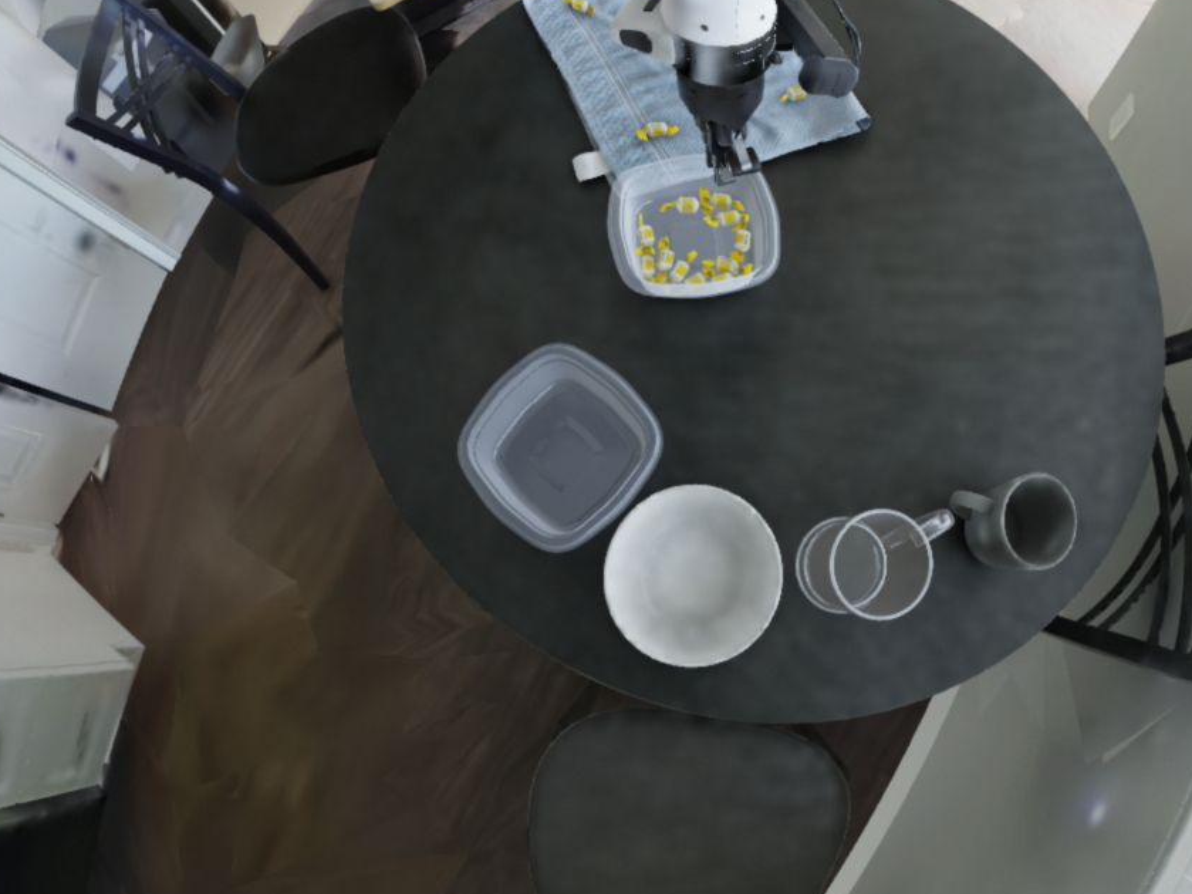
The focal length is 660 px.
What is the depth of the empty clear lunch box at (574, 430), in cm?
63.2
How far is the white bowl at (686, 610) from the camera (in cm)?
59.4
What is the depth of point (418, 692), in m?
1.422
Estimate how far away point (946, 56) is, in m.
0.692
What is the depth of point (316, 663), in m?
1.488
